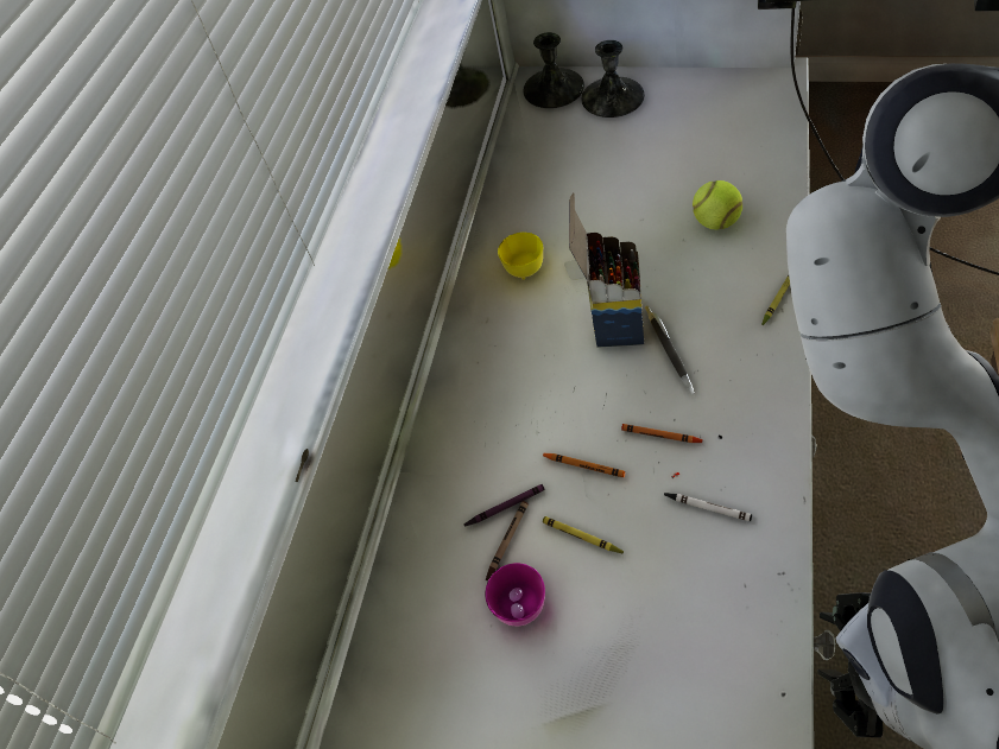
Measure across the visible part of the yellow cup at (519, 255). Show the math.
Physical size ≈ 5.9 cm
Endpoints: (502, 265), (542, 243)
Size in pixels = √((542 − 502)² + (265 − 243)²) = 46 px
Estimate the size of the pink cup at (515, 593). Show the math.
Physical size ≈ 5.9 cm
Endpoints: (494, 615), (538, 572)
Size in pixels = √((538 − 494)² + (615 − 572)²) = 62 px
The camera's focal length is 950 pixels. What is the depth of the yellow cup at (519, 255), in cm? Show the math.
Depth = focal length × physical size ÷ size in pixels = 950 × 5.9 ÷ 46 = 121.8 cm
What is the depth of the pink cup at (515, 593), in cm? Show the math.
Depth = focal length × physical size ÷ size in pixels = 950 × 5.9 ÷ 62 = 90.4 cm
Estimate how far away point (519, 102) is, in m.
1.443
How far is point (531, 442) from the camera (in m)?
1.061
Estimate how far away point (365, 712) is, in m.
0.894
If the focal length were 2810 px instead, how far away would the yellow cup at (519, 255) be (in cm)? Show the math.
Depth = focal length × physical size ÷ size in pixels = 2810 × 5.9 ÷ 46 = 360.4 cm
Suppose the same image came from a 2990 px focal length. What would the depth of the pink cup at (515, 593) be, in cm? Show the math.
Depth = focal length × physical size ÷ size in pixels = 2990 × 5.9 ÷ 62 = 284.5 cm
